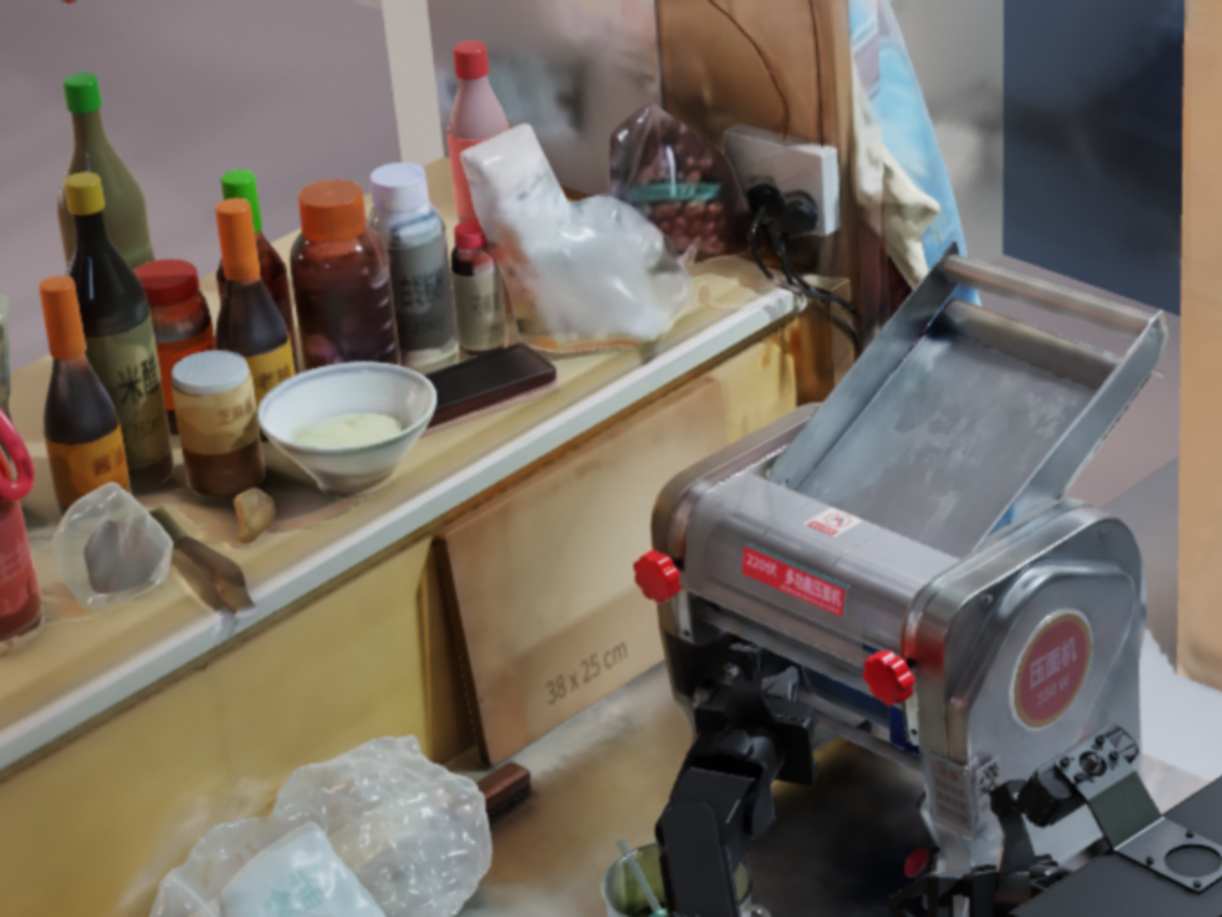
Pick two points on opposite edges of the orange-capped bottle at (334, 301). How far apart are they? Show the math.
Physical size ~ 9.1 cm
Edge pixels: (296, 306), (391, 294)
Size in pixels = sqrt((391 - 296)**2 + (306 - 294)**2) = 96 px
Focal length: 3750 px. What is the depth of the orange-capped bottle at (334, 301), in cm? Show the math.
Depth = focal length * physical size / size in pixels = 3750 * 9.1 / 96 = 355.5 cm
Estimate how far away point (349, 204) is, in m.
3.486
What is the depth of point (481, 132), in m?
3.630
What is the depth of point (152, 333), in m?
3.439
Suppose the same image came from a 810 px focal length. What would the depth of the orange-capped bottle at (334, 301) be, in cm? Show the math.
Depth = focal length * physical size / size in pixels = 810 * 9.1 / 96 = 76.8 cm
